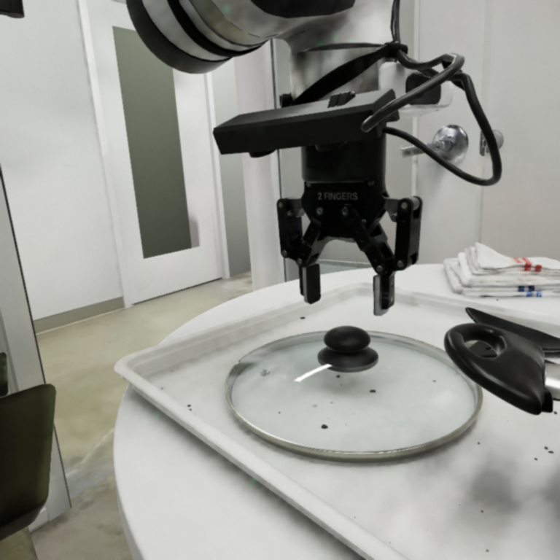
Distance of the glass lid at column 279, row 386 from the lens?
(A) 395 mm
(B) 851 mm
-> (A)
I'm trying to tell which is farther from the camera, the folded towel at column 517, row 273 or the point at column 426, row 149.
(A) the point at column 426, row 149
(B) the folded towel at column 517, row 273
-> (B)
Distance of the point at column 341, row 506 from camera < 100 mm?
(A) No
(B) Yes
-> (A)
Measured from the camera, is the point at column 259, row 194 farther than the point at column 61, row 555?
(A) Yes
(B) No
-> (A)
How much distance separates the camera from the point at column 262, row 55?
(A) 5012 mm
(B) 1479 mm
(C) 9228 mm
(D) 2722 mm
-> (B)
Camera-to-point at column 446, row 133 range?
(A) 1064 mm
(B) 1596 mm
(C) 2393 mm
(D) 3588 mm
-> (A)
